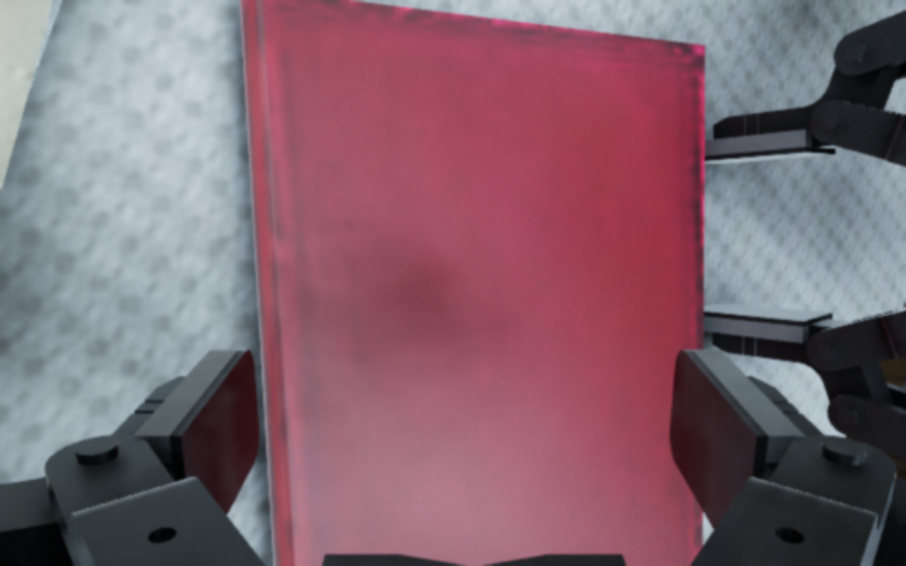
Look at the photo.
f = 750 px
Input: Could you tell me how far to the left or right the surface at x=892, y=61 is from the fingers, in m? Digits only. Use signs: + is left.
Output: -0.114
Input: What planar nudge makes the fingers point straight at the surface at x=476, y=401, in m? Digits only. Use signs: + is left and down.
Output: (-0.004, 0.025)
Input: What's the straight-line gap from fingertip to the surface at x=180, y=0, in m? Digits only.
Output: 0.105
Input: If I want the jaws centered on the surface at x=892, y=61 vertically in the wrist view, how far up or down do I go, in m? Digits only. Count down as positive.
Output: -0.062
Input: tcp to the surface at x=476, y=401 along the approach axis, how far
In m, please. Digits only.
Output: 0.050
